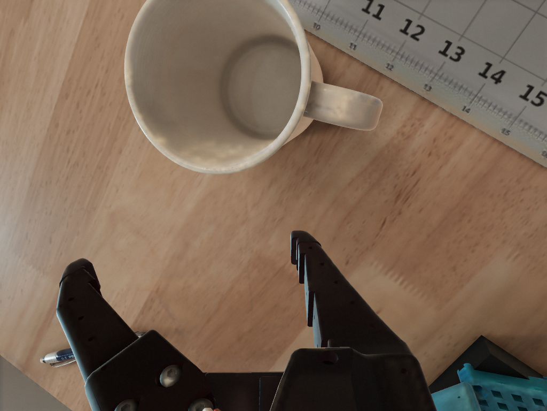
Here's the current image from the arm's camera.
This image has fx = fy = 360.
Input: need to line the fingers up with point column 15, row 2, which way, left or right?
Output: Left.
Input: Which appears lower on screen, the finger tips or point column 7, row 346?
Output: Point column 7, row 346.
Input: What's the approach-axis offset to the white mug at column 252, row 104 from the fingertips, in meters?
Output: ~0.117 meters.
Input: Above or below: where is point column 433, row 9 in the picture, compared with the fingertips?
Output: Above.
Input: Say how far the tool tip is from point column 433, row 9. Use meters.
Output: ~0.164 meters.
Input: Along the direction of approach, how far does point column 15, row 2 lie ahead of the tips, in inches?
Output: ~7.6 inches.
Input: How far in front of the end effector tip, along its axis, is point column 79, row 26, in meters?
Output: ~0.173 meters.
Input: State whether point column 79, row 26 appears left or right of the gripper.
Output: Left.
